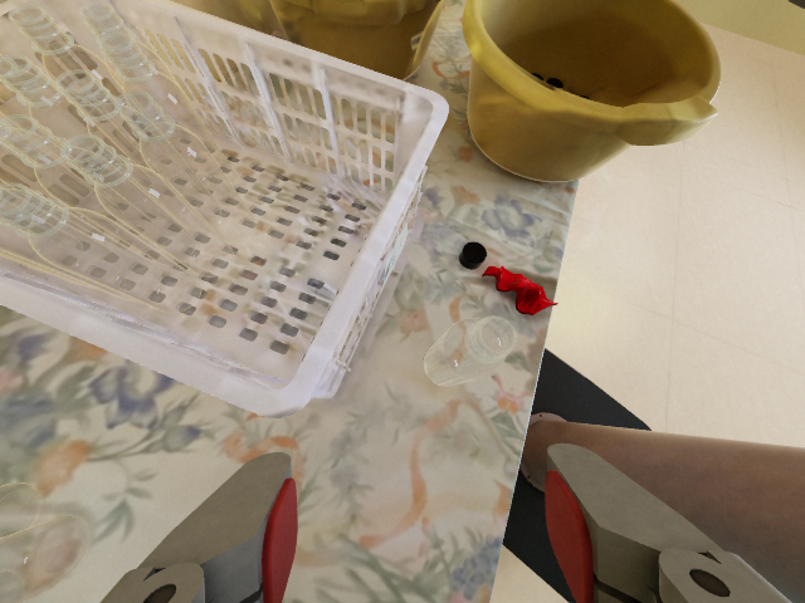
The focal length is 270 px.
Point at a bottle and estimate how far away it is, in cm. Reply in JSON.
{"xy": [185, 243], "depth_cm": 27.8}
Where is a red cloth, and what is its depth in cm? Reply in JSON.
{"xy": [530, 290], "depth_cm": 36.5}
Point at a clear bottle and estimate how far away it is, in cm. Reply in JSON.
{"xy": [448, 366], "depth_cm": 23.0}
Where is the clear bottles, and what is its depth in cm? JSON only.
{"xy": [98, 255], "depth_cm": 21.7}
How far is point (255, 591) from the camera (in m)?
0.08
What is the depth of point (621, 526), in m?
0.07
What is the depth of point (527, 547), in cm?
64.2
